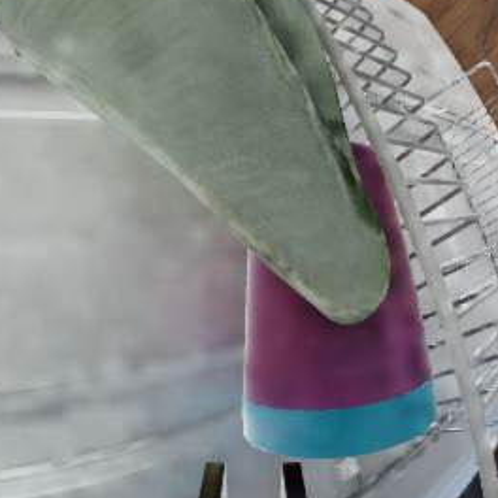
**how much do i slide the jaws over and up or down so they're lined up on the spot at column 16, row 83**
5.4 inches left / 6.6 inches up

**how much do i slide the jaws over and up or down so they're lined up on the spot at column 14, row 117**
5.0 inches left / 5.7 inches up

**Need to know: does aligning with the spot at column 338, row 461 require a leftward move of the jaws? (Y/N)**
N

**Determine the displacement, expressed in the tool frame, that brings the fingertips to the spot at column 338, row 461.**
1.9 inches right / 1.9 inches down / 2.4 inches forward

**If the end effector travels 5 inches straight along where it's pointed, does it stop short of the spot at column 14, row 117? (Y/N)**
N

